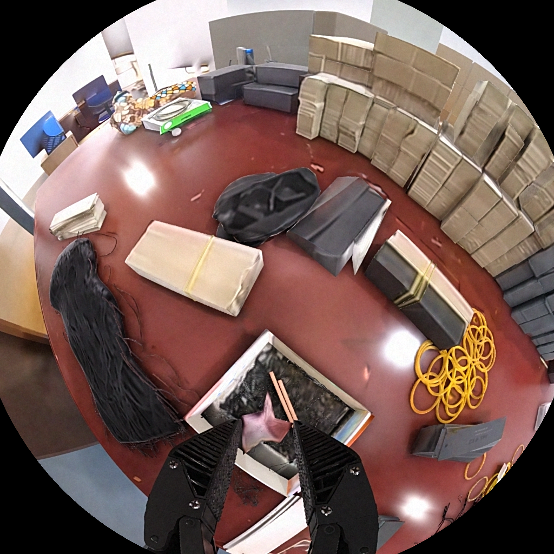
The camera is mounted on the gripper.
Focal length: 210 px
The scrap located at (252, 426) lies at roughly 11 cm from the camera.
Straight-line distance, the scrap located at (252, 426) to point (421, 266): 20 cm.
In camera coordinates, point (205, 325) has a depth of 18 cm.
Relative to the camera, point (404, 103) sits at a depth of 16 cm.
Between point (125, 263) and point (293, 332), the one lying at greater depth is point (125, 263).
